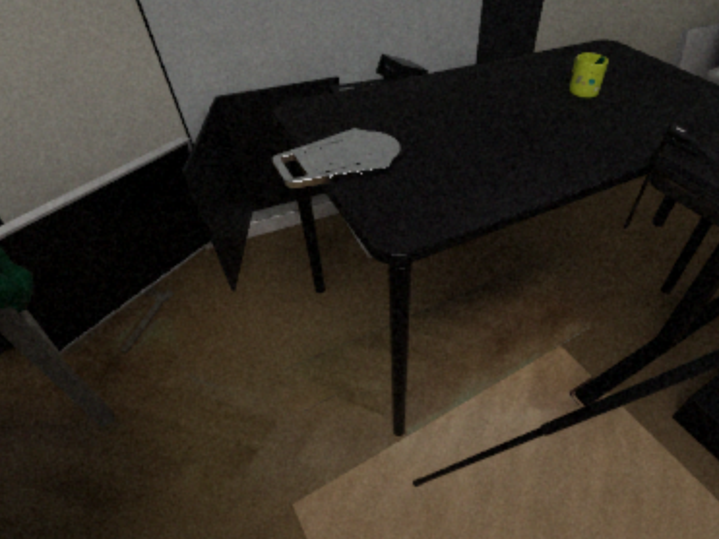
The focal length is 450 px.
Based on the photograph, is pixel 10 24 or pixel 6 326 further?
pixel 10 24

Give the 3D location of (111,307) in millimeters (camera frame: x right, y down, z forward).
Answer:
(-799, 139, 1675)

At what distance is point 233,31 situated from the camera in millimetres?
1543

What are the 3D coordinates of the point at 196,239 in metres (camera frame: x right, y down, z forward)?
(-0.593, -0.105, 1.885)

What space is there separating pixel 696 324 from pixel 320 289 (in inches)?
55.29

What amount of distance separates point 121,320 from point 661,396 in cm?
188.8

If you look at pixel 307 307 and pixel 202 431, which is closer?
pixel 202 431

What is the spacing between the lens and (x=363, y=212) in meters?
0.912

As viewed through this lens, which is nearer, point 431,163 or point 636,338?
point 431,163

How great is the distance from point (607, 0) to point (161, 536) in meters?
2.584

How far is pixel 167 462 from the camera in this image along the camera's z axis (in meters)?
1.357

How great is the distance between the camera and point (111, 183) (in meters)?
1.476

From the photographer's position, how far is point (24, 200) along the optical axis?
1675 millimetres

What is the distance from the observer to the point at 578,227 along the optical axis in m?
1.935

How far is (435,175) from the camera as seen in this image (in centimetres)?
99.1

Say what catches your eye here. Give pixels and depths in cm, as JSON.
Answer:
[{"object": "yellow cup", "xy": [584, 68], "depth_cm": 118.6}]

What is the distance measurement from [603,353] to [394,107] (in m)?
1.080

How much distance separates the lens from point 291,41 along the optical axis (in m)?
1.613
